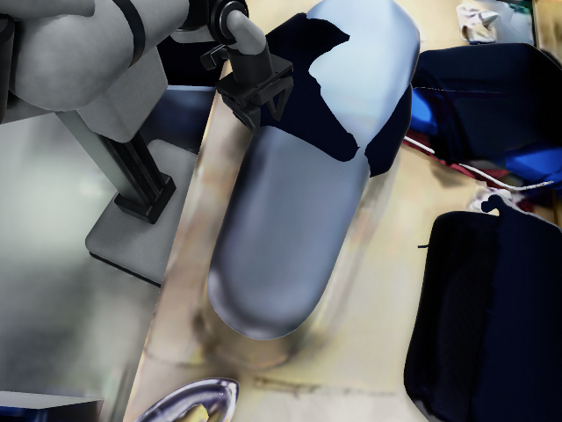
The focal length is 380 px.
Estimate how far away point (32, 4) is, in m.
0.201
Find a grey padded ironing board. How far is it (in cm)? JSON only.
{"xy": [275, 286], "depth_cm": 58.3}
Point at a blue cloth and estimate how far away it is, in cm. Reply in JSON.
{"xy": [435, 101], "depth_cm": 80.8}
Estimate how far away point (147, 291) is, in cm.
138.3
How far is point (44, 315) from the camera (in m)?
1.332
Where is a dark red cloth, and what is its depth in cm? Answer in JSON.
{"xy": [467, 173], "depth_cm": 80.3}
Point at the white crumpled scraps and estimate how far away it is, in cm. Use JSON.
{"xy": [466, 17], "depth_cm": 98.8}
